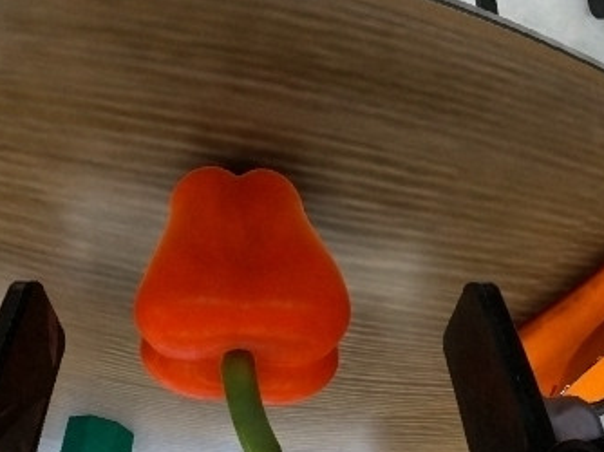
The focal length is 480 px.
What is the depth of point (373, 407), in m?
0.215
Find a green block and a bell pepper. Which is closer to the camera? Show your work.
Green block: pixel (85, 443), depth: about 20.9 cm
Bell pepper: pixel (266, 333), depth: about 8.7 cm
Compare the depths: 8.7 < 20.9
Closer: bell pepper
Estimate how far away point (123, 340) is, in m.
0.181
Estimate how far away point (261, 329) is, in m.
0.087
